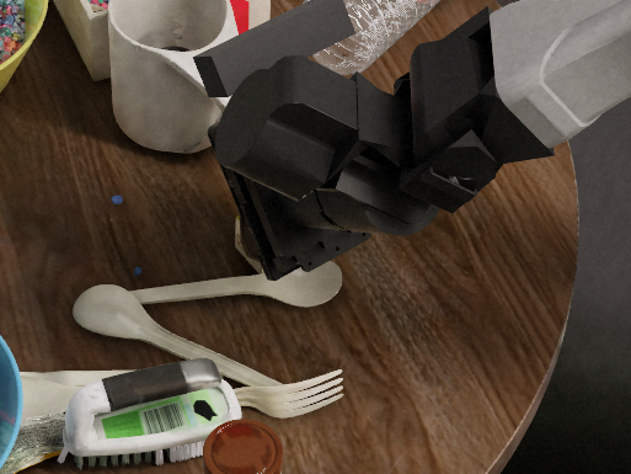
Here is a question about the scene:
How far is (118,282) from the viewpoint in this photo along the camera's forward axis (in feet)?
4.349

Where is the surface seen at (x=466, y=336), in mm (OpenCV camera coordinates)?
(95, 63, 1306)

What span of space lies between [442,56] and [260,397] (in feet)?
0.863

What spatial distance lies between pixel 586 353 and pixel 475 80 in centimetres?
113.7

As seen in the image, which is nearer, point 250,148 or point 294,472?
point 250,148

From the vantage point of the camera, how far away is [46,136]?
140.3cm

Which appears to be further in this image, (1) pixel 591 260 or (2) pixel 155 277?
(1) pixel 591 260

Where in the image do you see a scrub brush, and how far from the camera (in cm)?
(92, 420), 119.9 cm

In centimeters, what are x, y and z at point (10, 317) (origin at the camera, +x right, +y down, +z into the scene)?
(-19.1, 5.0, 130.5)

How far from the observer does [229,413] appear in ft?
4.031

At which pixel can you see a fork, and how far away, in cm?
[262, 401], 125.7 cm

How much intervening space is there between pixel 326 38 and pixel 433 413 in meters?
0.242

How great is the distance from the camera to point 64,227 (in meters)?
1.353

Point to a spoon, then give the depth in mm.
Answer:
[107,313], 1295 mm

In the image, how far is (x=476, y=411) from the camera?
1270 mm

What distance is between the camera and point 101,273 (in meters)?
1.329

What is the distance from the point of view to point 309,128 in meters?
1.098

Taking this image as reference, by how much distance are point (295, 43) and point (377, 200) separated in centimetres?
11.5

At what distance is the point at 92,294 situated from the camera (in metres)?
1.307
